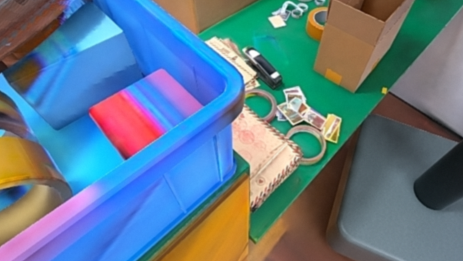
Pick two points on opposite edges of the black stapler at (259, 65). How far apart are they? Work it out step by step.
Real size ≈ 13.1 cm
Edges: (243, 48), (279, 86)
Size in the image = √((279 − 243)² + (86 − 48)²) = 52 px
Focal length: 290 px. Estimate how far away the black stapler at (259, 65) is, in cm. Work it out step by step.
Distance from the camera = focal length × real size / size in the image = 290 × 13.1 / 52 = 73.1 cm
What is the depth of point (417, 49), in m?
0.83
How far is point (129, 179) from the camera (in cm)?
14.2
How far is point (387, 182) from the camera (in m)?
1.08
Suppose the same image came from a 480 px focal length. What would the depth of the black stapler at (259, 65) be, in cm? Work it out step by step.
Distance from the camera = focal length × real size / size in the image = 480 × 13.1 / 52 = 120.9 cm
